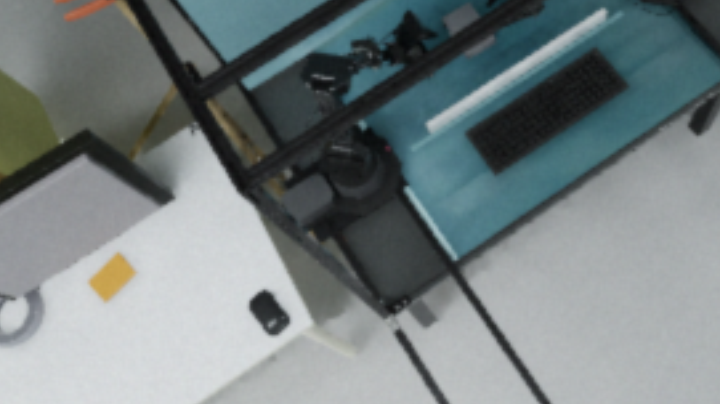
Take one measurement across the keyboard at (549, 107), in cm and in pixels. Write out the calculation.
Physical size ≈ 39.6 cm
Opposite edges: (480, 154), (612, 66)
Size in pixels = √((612 − 480)² + (154 − 66)²) = 159 px
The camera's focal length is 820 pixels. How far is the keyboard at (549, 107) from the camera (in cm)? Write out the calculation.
Distance from the camera = focal length × physical size / size in pixels = 820 × 39.6 / 159 = 204.2 cm
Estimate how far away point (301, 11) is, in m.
2.070
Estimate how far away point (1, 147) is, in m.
2.464
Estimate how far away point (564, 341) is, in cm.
251.9
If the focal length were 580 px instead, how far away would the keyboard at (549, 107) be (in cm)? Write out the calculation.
Distance from the camera = focal length × physical size / size in pixels = 580 × 39.6 / 159 = 144.5 cm
